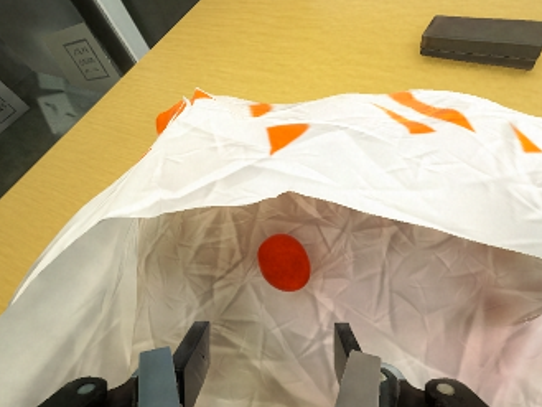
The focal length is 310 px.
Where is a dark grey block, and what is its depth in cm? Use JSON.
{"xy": [519, 42], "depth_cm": 34.3}
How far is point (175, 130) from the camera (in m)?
0.161
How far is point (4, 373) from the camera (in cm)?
10.4
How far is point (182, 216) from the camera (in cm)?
31.7
